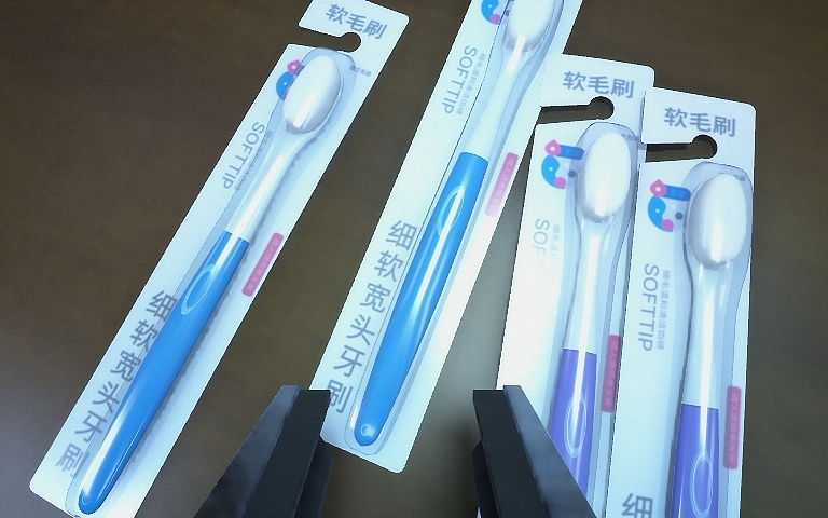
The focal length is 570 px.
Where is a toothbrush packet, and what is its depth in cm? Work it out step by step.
Pixel: (479, 100)
Endpoints: (389, 198), (491, 237)
Size in the image = sqrt((491 - 389)^2 + (237 - 198)^2) = 109 px
Real size ≈ 4.1 cm
Distance from the camera = focal length * real size / size in the image = 570 * 4.1 / 109 = 21.4 cm
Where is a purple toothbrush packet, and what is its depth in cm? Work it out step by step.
Pixel: (699, 398)
Endpoints: (626, 302), (748, 313)
Size in the image = sqrt((748 - 626)^2 + (313 - 302)^2) = 122 px
Real size ≈ 4.1 cm
Distance from the camera = focal length * real size / size in the image = 570 * 4.1 / 122 = 19.2 cm
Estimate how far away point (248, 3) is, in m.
0.245
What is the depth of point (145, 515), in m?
0.200
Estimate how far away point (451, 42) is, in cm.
23.1
